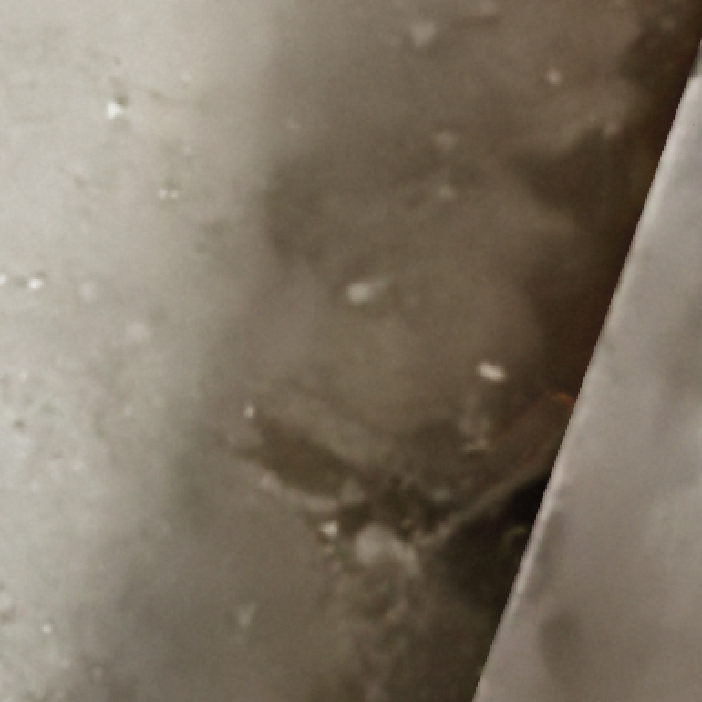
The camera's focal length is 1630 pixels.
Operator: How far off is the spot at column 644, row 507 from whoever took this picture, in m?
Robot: approximately 0.561 m
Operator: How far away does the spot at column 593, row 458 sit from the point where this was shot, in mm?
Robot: approximately 567 mm
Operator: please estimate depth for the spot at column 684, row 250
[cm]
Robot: approximately 58.7 cm
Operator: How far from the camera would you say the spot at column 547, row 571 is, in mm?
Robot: approximately 556 mm
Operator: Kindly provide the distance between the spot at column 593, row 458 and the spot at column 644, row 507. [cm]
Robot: approximately 2.4 cm
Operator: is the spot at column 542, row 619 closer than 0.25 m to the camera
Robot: no
